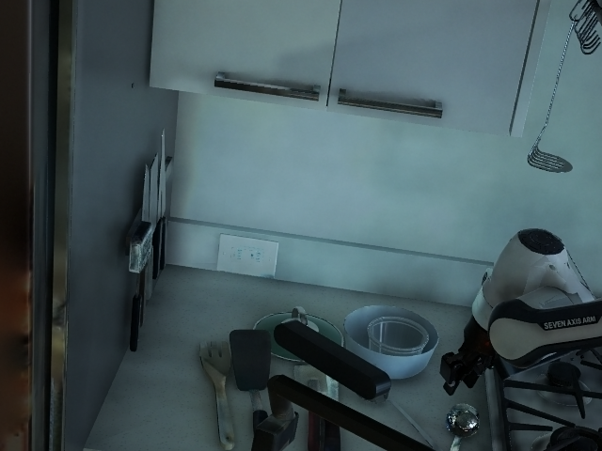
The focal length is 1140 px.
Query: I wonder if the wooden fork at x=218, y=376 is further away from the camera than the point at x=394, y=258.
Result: no
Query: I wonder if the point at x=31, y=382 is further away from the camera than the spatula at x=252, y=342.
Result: no
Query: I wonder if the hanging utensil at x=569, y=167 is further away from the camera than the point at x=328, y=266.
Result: no
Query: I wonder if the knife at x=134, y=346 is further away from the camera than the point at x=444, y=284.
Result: no
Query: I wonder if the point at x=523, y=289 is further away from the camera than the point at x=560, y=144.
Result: no
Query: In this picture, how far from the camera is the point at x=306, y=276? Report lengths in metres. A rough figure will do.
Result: 2.4m
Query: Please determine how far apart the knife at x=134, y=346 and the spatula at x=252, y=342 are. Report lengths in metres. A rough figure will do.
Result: 0.2m
